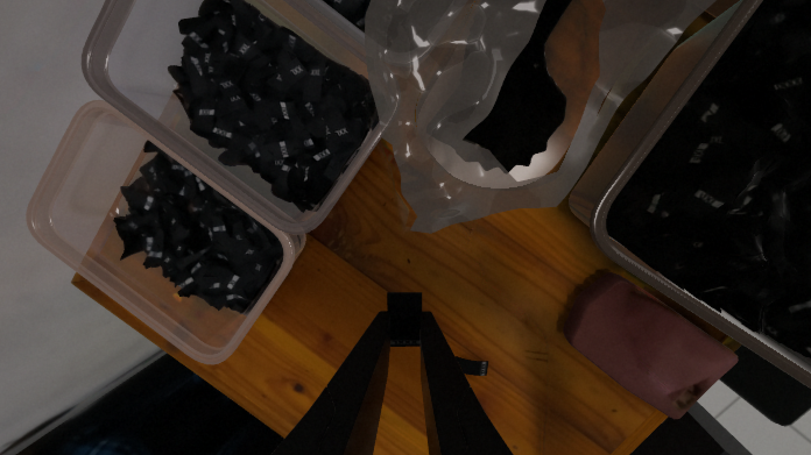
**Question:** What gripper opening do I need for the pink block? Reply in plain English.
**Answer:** About 6.6 cm.

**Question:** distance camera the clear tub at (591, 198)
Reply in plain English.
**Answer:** Around 16.7 cm.

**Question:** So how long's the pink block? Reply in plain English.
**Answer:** 11.0 cm or so.

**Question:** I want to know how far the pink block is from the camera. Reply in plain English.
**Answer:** The camera is 20.1 cm from the pink block.

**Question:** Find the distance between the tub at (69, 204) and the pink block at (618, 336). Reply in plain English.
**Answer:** It comes to 41.8 cm.

